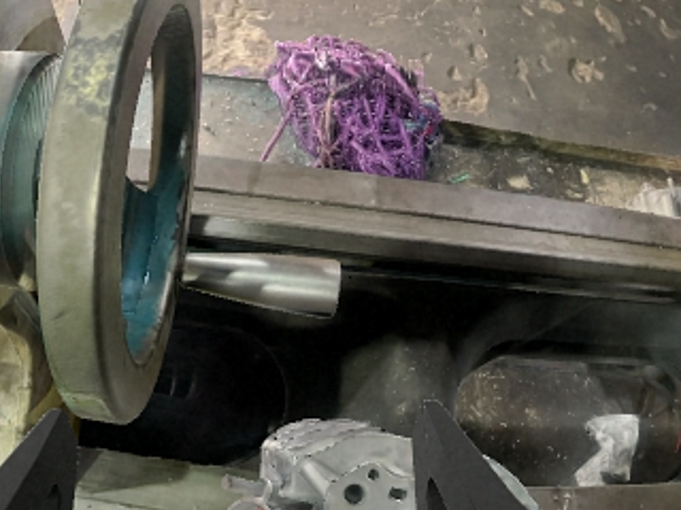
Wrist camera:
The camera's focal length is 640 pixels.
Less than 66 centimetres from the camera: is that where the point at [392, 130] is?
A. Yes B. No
B
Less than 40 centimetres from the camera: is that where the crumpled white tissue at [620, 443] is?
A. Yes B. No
B
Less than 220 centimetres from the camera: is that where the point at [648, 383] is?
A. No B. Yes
B
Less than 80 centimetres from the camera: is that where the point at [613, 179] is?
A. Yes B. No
B
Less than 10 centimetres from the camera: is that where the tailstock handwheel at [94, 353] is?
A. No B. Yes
A
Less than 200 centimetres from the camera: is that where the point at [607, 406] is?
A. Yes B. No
A
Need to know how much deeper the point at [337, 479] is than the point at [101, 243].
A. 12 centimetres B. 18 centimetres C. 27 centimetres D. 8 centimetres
B
